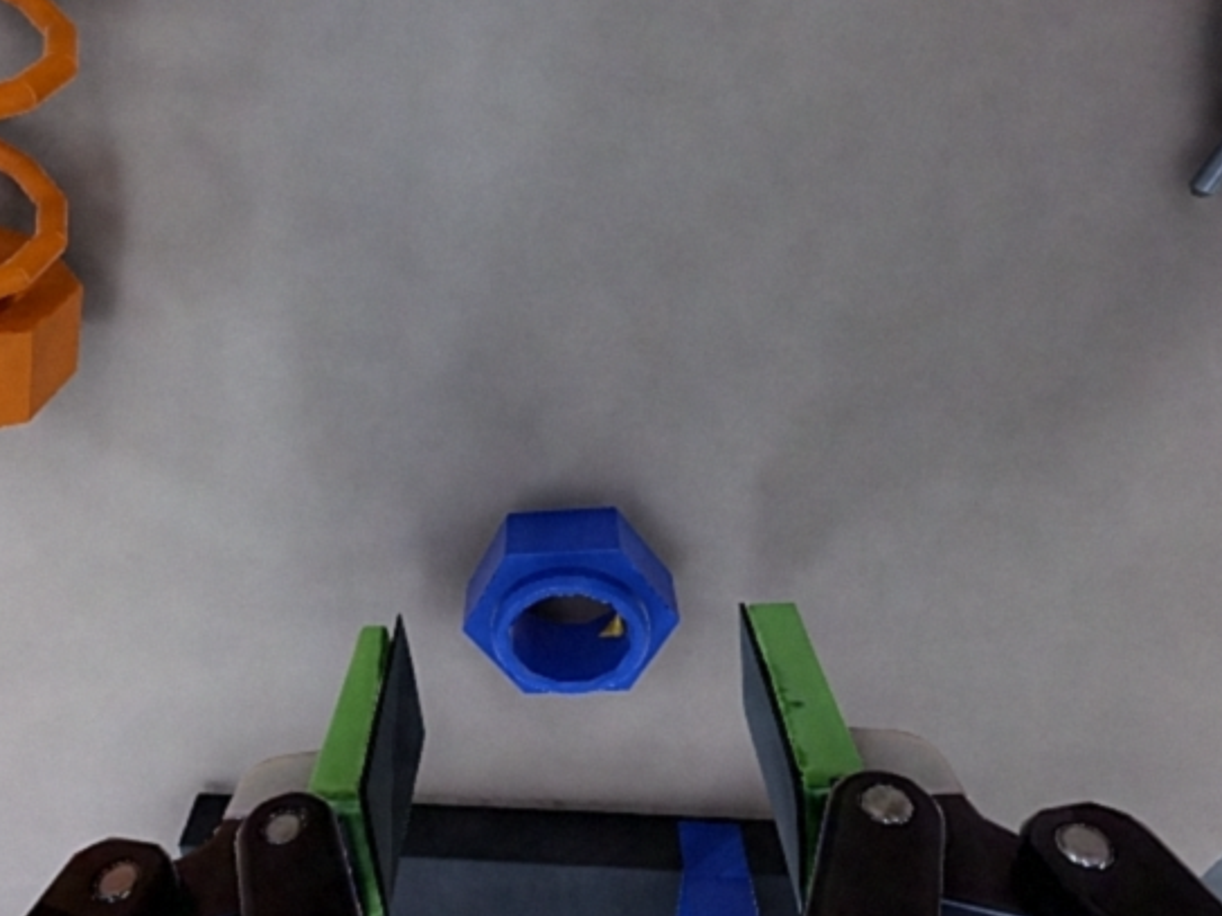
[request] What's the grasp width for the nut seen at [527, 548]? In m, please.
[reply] 0.04 m
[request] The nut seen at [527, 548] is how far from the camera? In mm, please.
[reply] 156 mm
